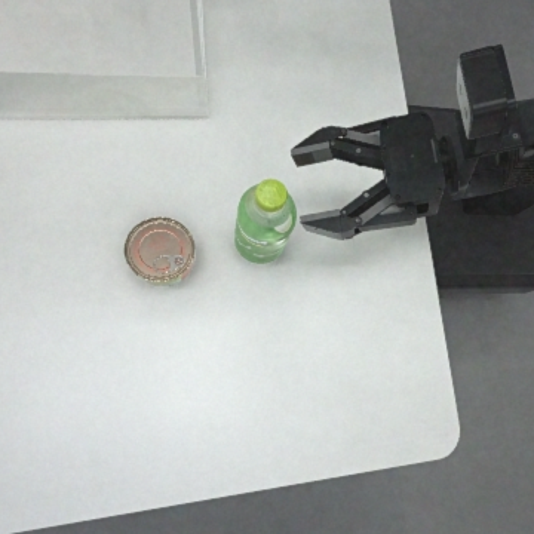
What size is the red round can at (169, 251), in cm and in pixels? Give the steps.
True size ≈ 7.6 cm
Opposite edges: (124, 251), (195, 251)
Apparent size = 195 - 124 = 71 px
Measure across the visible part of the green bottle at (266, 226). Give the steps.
True size ≈ 5.7 cm
Opposite edges: (236, 218), (290, 233)
Apparent size = √((290 - 236)² + (233 - 218)²) = 56 px
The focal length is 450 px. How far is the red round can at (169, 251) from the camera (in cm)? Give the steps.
Distance = focal length × true size / apparent size = 450 × 7.6 / 71 = 48.2 cm
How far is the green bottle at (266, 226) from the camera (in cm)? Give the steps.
Distance = focal length × true size / apparent size = 450 × 5.7 / 56 = 45.8 cm
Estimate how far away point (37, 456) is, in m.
0.464
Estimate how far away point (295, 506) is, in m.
1.232
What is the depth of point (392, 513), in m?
1.286
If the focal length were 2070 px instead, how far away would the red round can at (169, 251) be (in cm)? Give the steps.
Distance = focal length × true size / apparent size = 2070 × 7.6 / 71 = 221.6 cm
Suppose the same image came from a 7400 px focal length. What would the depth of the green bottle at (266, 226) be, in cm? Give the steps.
Distance = focal length × true size / apparent size = 7400 × 5.7 / 56 = 753.2 cm
